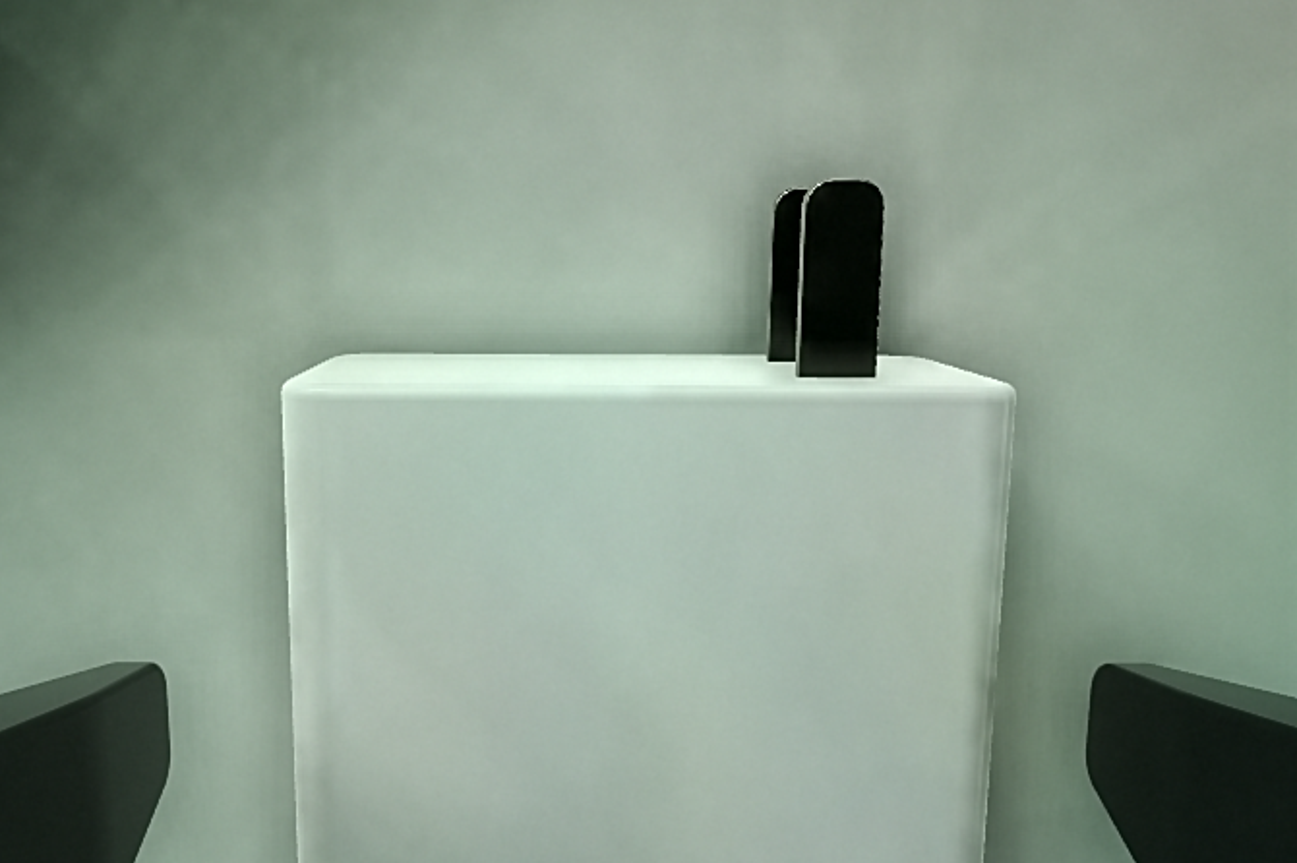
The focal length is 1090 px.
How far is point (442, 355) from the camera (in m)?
0.107
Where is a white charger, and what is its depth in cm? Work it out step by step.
Pixel: (713, 571)
Opposite edges: (288, 577), (1002, 577)
Size in the image = 1002 − 288 = 714 px
Physical size ≈ 5.6 cm
Depth = focal length × physical size / size in the image = 1090 × 5.6 / 714 = 8.5 cm
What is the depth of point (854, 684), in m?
0.087
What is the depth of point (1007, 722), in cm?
11.5
